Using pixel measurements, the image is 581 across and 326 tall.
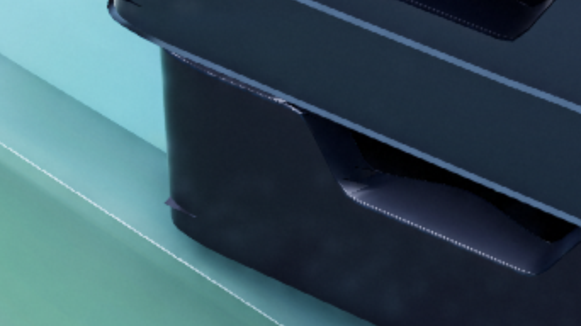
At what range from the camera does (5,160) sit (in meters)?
0.574

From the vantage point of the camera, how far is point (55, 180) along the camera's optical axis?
1.862ft

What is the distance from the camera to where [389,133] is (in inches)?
18.13

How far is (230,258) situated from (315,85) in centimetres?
9.9

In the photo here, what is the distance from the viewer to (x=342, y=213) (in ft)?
1.621

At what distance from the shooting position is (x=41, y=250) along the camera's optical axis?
0.548m

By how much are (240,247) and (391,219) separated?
6.9 cm

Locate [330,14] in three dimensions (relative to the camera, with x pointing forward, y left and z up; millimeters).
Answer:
(437, -10, 37)

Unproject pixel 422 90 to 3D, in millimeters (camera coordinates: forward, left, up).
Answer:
(441, -33, 18)

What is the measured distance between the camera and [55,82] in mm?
599

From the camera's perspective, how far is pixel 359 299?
0.521 meters

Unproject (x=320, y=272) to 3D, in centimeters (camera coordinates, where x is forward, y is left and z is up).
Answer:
(52.3, -0.9, -3.3)

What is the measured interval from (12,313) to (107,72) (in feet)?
0.351

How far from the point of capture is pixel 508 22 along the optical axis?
0.415 metres

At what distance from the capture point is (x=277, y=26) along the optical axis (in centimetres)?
45.5

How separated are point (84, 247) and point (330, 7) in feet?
0.488

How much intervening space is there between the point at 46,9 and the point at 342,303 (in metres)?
0.171
